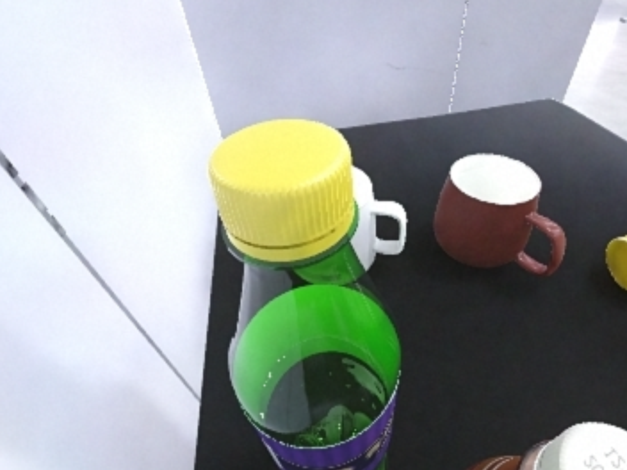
(1) Report the point-to-point distance between the green soda bottle @ (289, 374) and the red mug @ (467, 214). Report lengths in mm.
Solution: roughly 255 mm
(2) Distance from the surface at (50, 413) to the surface at (515, 70) (mm)?
Solution: The distance is about 735 mm.
(3) Has the green soda bottle @ (289, 374) got more than 57 mm of space between it and the camera?
Solution: Yes
(4) Please tell me the depth of the red mug @ (467, 214) as seen from the camera. Report lengths in mm.
Solution: The depth is 298 mm.
(5) I'm wondering how far the surface at (102, 52) is from the surface at (177, 351). Report lengths in mm.
Solution: It comes to 200 mm.
